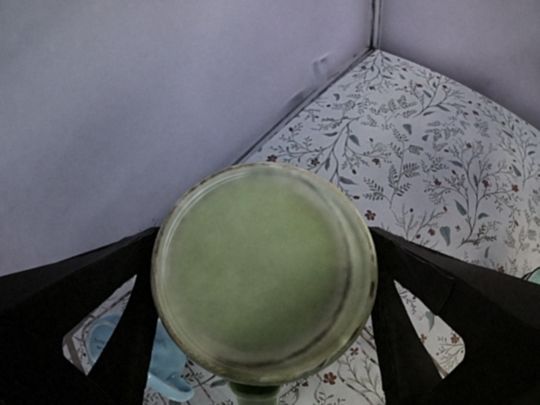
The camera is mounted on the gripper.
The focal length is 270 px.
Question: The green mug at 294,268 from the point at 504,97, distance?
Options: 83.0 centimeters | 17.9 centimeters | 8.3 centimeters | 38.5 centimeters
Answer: 83.0 centimeters

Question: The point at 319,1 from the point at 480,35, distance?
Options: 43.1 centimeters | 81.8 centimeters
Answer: 43.1 centimeters

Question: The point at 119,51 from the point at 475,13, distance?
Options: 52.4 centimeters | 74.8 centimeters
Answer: 74.8 centimeters

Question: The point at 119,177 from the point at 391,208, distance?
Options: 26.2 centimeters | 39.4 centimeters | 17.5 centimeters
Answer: 39.4 centimeters

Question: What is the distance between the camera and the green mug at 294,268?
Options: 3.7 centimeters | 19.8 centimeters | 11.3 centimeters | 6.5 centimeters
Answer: 6.5 centimeters

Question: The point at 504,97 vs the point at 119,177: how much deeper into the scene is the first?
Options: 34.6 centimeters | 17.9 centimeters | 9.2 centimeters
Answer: 17.9 centimeters

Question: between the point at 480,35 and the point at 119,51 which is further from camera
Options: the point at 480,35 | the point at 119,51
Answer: the point at 480,35

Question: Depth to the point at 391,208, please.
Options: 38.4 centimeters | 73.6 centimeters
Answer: 38.4 centimeters

